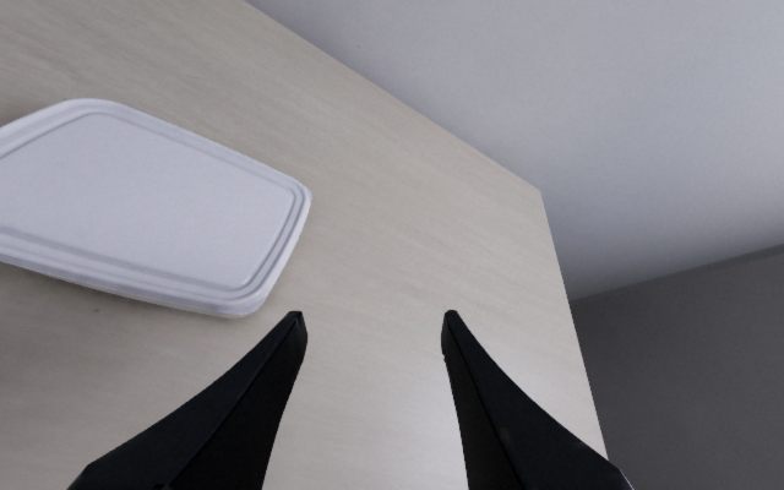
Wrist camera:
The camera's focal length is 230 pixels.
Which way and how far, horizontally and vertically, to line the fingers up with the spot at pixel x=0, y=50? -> left: 14.3 inches and up: 5.8 inches
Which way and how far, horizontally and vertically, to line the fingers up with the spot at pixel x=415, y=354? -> right: 1.4 inches and down: 5.6 inches
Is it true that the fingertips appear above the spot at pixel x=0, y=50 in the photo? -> no
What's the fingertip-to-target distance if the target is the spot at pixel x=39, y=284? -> 9.7 inches
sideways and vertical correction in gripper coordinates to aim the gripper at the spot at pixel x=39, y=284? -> left: 9.4 inches and down: 0.5 inches
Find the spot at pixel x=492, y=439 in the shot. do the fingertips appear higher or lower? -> higher
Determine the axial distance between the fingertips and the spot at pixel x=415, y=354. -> 3.4 inches
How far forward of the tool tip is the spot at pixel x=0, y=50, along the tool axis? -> 8.0 inches
